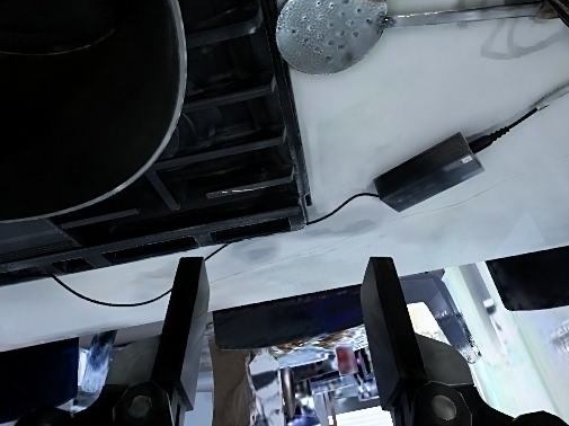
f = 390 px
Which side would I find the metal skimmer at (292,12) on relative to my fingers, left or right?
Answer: To bring the tool in line with the metal skimmer, nudge it right.
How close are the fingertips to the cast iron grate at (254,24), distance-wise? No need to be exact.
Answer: The gap from the gripper tips to the cast iron grate is around 0.19 meters.
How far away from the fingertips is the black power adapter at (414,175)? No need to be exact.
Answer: Right now, the black power adapter at (414,175) is 0.36 meters from the gripper tips.
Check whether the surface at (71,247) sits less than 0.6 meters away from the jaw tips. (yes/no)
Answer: yes
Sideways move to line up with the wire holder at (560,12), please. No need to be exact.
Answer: Seen from the wrist camera, the wire holder is offset from the fingertips by 0.19 meters right.
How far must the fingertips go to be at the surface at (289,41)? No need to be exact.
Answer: The gap from the gripper tips to the surface at (289,41) is around 0.22 meters.
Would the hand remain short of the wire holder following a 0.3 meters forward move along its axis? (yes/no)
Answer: no
